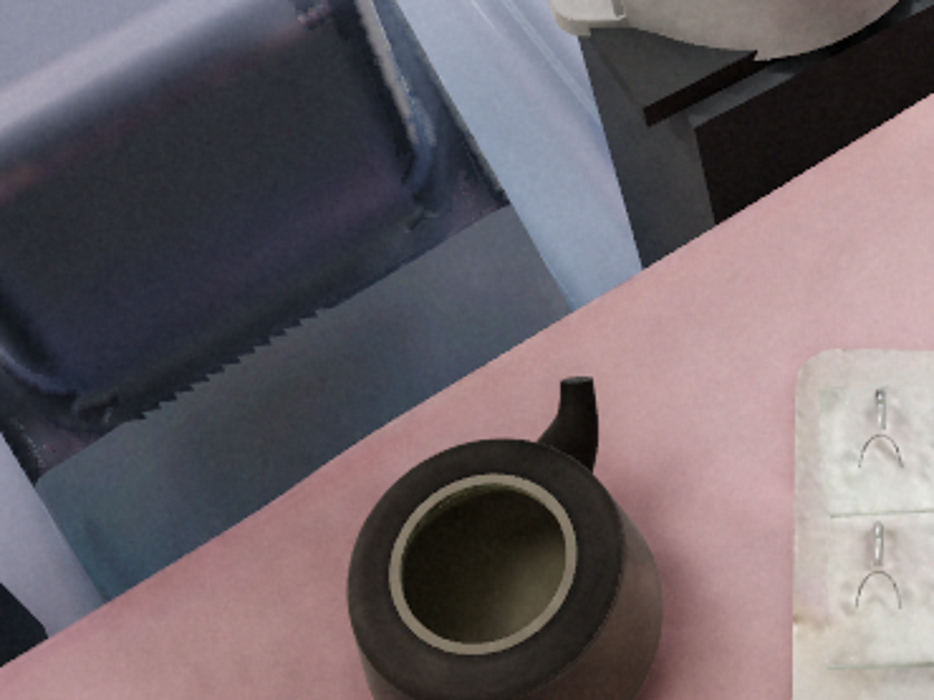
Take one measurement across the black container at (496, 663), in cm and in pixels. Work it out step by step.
Actual span ≈ 9.3 cm
Opposite edges: (356, 641), (645, 541)
Apparent span = √((645 - 356)² + (641 - 541)²) = 306 px
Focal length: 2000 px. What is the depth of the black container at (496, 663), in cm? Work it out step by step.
Depth = focal length · actual span / apparent span = 2000 · 9.3 / 306 = 60.8 cm
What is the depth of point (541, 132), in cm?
122.4
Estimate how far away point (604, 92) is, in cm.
92.9
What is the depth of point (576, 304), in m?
1.14
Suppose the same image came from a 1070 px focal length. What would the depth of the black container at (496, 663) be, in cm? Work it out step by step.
Depth = focal length · actual span / apparent span = 1070 · 9.3 / 306 = 32.5 cm
